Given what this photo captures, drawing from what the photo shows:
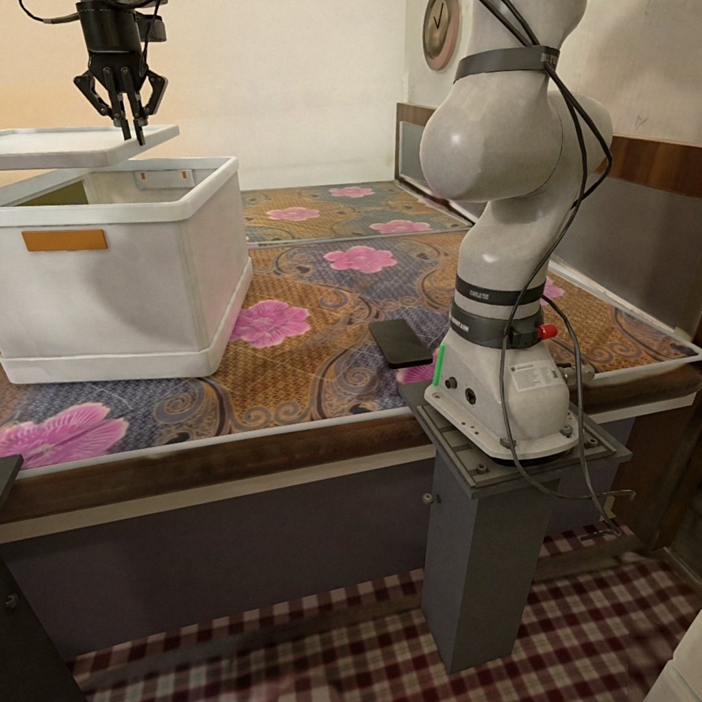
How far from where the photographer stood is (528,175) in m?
0.49

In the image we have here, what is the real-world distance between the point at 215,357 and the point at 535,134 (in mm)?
589

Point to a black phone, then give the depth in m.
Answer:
(413, 352), 0.851 m

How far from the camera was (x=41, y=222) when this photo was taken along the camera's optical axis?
663mm

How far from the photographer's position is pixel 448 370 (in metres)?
0.65

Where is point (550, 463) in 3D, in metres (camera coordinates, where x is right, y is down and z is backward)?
(0.250, 0.141, -0.583)

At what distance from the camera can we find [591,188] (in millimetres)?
553

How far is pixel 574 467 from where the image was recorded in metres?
0.58

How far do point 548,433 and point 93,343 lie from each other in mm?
705

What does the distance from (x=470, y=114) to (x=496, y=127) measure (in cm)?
2.8

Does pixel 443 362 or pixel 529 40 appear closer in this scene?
pixel 529 40

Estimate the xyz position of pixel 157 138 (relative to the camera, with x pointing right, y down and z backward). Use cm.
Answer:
(-35.5, -39.0, -85.4)

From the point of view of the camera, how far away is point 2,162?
1.983 ft

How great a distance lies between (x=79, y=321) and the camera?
747 millimetres

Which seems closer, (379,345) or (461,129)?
(461,129)

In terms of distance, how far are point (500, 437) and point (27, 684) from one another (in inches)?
28.57

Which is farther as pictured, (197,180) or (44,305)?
(197,180)

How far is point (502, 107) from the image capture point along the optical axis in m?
0.45
